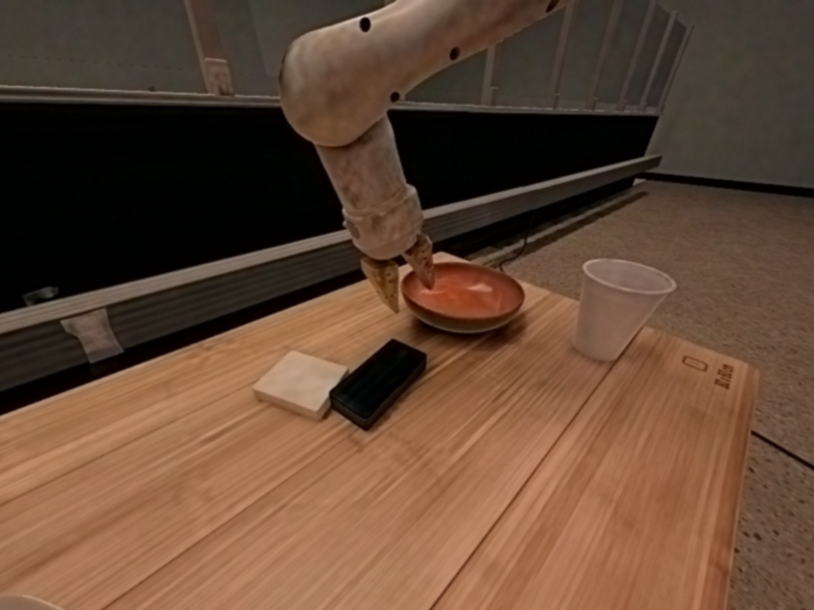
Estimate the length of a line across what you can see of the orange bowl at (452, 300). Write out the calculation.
Physical size ≈ 20.0 cm
Edges: (403, 296), (524, 296)
Apparent size = 524 - 403 = 121 px
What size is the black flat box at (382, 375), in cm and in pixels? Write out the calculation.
Physical size ≈ 13.0 cm
Edges: (343, 416), (411, 347)
Apparent size = √((411 - 343)² + (416 - 347)²) = 97 px
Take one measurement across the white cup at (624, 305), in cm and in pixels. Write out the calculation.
Physical size ≈ 13.3 cm
Edges: (618, 355), (631, 262)
Apparent size = √((631 - 618)² + (355 - 262)²) = 94 px
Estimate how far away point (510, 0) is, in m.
0.22
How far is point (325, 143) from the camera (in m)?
0.28
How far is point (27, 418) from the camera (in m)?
0.36
